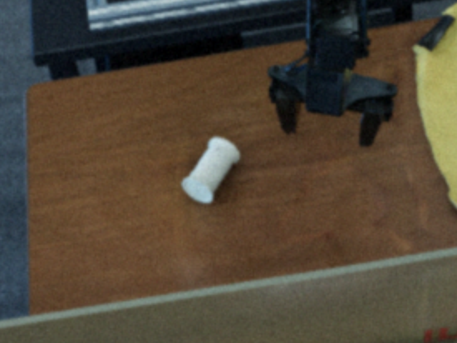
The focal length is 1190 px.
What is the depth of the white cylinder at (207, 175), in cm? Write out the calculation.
True size ≈ 5.7 cm
Endpoints: (193, 198), (229, 141)
Size in the image = √((229 − 193)² + (198 − 141)²) = 67 px
Depth = focal length × true size / size in the image = 1190 × 5.7 / 67 = 101.2 cm
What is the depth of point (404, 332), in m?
0.86
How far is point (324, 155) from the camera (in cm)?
103.8
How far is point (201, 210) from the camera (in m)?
1.02
